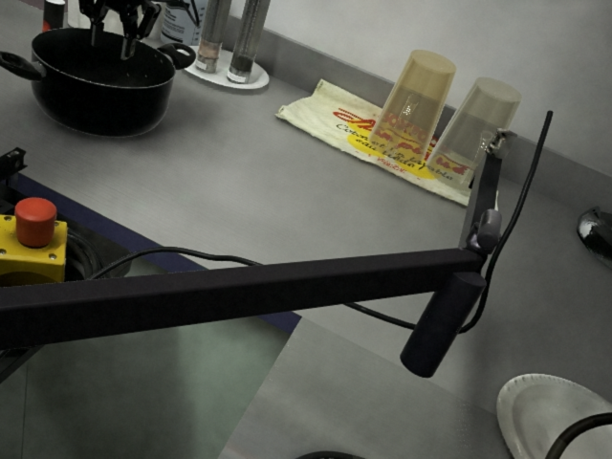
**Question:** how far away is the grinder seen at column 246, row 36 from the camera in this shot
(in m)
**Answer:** 1.288m

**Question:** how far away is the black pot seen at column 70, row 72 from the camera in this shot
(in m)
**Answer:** 1.105m

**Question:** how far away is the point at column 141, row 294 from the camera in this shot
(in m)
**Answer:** 0.306m

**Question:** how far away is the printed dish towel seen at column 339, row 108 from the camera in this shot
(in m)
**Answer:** 1.413m

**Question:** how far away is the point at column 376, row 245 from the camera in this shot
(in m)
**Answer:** 0.986m

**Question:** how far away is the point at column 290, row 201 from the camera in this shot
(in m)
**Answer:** 1.014m

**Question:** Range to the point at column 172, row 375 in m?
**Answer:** 0.977m

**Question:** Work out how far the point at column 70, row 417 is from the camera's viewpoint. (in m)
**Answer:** 1.138m

